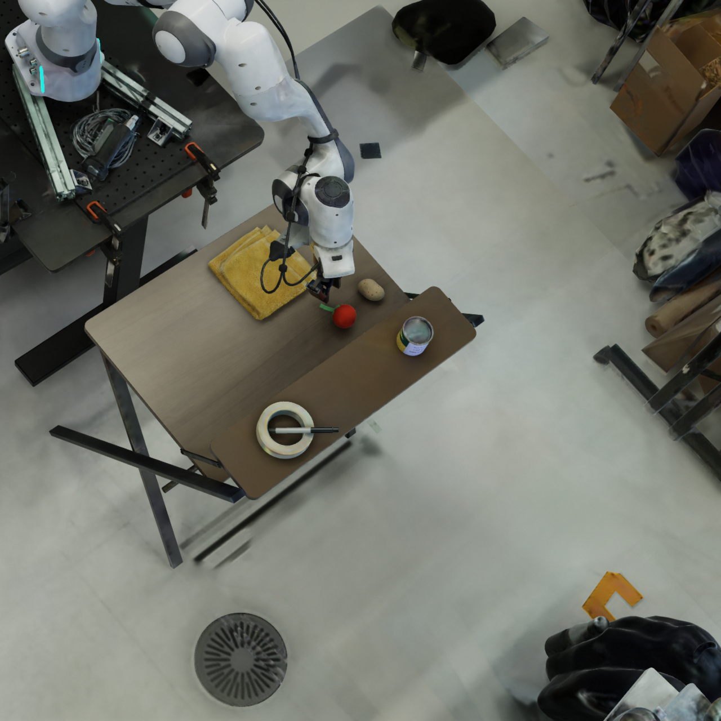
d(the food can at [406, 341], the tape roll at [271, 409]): 0.32 meters.
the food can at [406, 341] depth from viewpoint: 2.83 meters.
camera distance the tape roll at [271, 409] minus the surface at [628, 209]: -1.47 meters.
